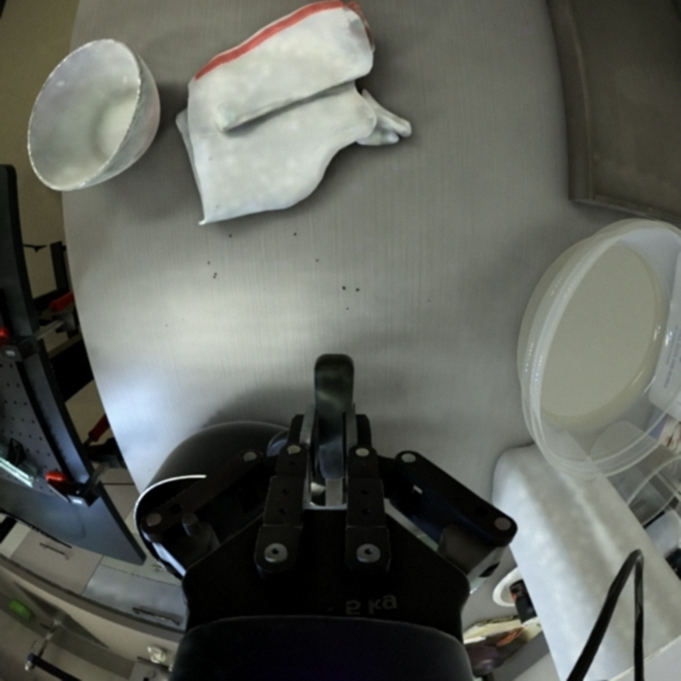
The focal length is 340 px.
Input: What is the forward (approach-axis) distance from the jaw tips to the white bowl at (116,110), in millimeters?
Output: The white bowl at (116,110) is 131 millimeters ahead.
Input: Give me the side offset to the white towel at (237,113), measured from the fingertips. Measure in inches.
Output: Should be 2.8 inches left.
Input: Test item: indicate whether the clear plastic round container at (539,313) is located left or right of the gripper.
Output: Looks like right.
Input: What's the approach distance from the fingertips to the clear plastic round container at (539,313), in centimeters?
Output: 7.4 centimeters more.
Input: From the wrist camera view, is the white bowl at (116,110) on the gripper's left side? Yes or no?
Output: Yes.
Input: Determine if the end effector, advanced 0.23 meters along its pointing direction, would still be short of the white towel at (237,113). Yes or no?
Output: No.
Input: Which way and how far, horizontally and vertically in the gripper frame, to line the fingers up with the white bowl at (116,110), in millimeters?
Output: You'd move 210 millimeters left and 231 millimeters up.
